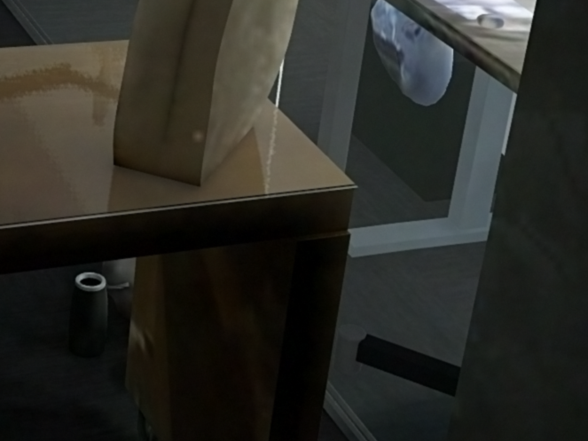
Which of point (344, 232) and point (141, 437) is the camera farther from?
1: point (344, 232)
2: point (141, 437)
2
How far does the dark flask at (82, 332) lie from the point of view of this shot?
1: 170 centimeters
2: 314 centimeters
2
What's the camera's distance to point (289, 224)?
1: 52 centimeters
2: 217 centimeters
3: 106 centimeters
2
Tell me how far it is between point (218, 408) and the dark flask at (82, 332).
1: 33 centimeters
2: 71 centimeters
2
